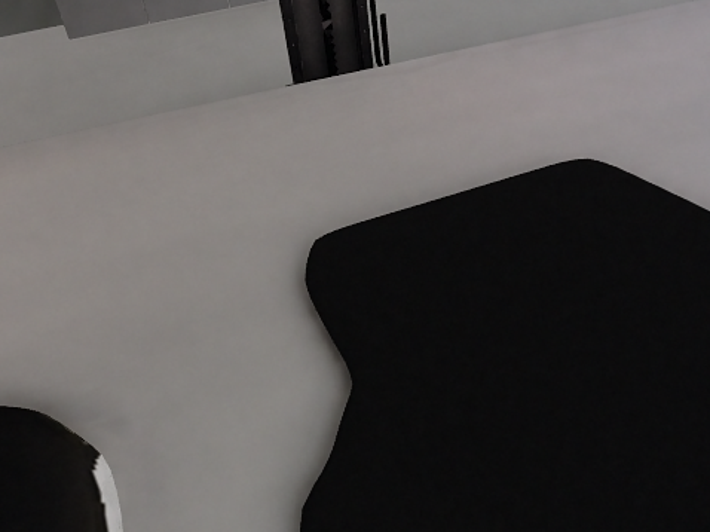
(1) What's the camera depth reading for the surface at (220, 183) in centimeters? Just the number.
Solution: 25.2
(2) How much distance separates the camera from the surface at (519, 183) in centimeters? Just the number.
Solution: 21.5
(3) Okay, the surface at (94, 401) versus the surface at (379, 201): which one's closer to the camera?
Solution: surface at (94, 401)
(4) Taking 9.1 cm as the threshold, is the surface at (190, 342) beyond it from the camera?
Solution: Yes.
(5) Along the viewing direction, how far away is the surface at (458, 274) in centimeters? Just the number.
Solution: 17.9
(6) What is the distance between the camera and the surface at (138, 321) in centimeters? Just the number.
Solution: 18.6
